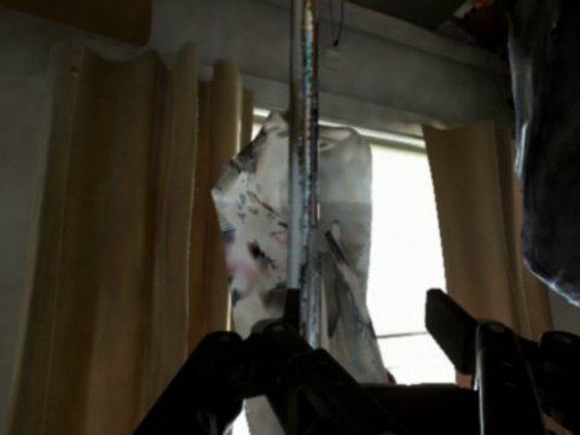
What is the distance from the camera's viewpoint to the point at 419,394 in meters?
0.084

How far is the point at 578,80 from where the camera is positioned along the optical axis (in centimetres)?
51.4

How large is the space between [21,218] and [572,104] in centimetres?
144.4

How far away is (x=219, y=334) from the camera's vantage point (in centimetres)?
11.0

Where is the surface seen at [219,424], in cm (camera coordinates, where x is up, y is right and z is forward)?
(-6.6, -2.3, 10.0)

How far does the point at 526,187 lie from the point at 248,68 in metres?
1.182

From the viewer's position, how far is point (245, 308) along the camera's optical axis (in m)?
0.256

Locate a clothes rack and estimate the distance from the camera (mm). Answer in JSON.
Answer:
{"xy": [307, 208], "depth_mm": 238}

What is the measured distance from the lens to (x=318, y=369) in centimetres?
8.4

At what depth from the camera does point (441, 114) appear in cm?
170.7

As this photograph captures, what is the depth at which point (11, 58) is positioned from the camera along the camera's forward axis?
3.577ft

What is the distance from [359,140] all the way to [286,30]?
4.737ft

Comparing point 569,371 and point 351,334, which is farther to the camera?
point 351,334

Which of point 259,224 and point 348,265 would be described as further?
point 259,224

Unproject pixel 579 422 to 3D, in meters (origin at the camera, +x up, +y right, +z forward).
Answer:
(-0.065, 0.092, 0.096)

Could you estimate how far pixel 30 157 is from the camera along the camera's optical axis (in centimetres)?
105.4

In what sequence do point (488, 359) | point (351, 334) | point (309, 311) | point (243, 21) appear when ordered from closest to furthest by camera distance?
point (488, 359)
point (351, 334)
point (309, 311)
point (243, 21)

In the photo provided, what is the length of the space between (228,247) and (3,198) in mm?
1135
